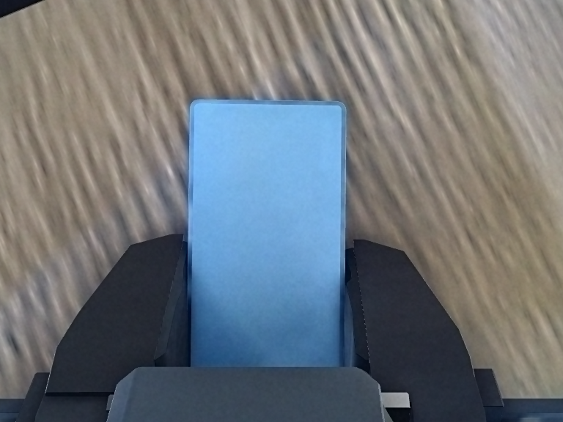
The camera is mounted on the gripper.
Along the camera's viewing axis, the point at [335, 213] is 139 mm out.
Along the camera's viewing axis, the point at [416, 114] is 170 mm out.
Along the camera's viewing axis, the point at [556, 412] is 115 mm out.
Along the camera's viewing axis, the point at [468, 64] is 170 mm out.
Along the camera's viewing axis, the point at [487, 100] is 170 mm out.
